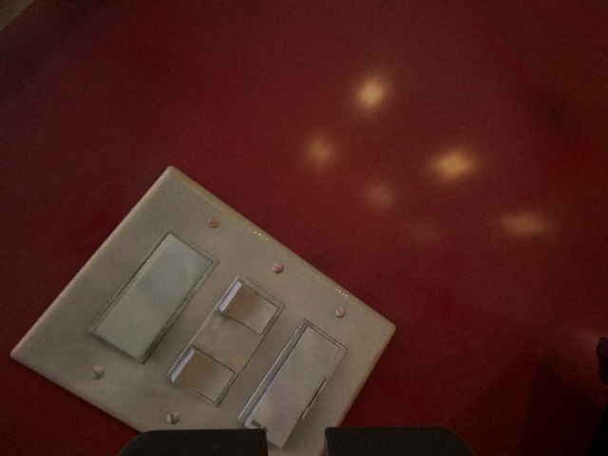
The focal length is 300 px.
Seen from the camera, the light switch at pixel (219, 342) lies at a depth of 16.3 cm.
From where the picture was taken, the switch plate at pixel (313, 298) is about 17.7 cm away.
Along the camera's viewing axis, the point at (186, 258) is 16.3 cm out.
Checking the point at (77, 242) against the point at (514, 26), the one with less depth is the point at (77, 242).
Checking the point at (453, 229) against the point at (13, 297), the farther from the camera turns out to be the point at (453, 229).
